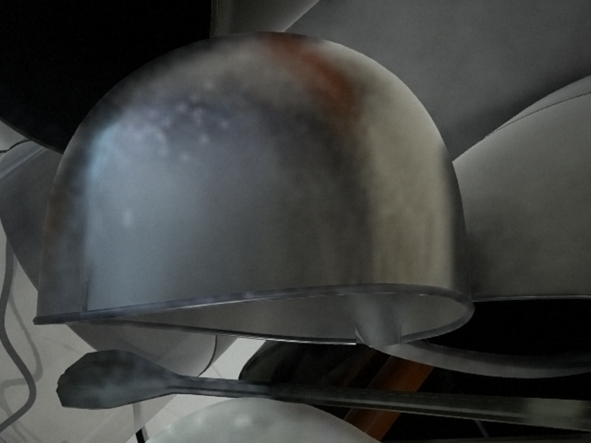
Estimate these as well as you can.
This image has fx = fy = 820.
* **the steel ladle at 209,196 vs the point at 559,107 closest:** steel ladle at 209,196
* **the point at 463,364 vs the point at 462,257 closest:** point at 462,257
* **the point at 144,44 vs the point at 59,305 closest:** point at 59,305
* **the point at 561,306 range from camera (centimetres):** 28.9
* **camera-to-point at 436,19 distance (centimetres):** 31.9
